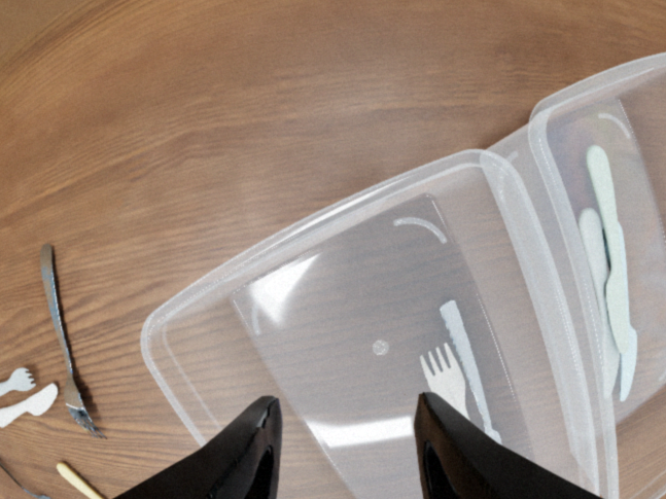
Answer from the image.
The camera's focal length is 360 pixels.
In 3D, how far are the fingertips from the pale green knife located at column 606, row 193?
A. 47.7 cm B. 12.4 cm C. 6.3 cm D. 24.3 cm
D
In 3D, how far are the fingertips from the white knife located at column 8, row 415?
A. 26.4 cm B. 43.5 cm C. 118.7 cm D. 71.9 cm
B
In 3D, how far are the fingertips from point column 426, row 115?
A. 4.5 cm B. 9.5 cm C. 20.0 cm
C
In 3D, how far are the fingertips from the silver fork located at column 75, row 411?
A. 16.5 cm B. 5.1 cm C. 29.7 cm D. 9.2 cm
C
In 3D, how far are the fingertips from the light grey fork located at column 25, row 383?
A. 53.4 cm B. 75.4 cm C. 37.8 cm
C
In 3D, how far are the fingertips from the yellow knife located at column 63, row 469?
A. 185.6 cm B. 39.6 cm C. 85.7 cm
B
Depth reading at point column 436, row 369?
A. 43.7 cm B. 79.2 cm C. 24.1 cm D. 143.6 cm
C
Compared with the jaws, is point column 126, row 389 on the left or the right?
A. left B. right
A
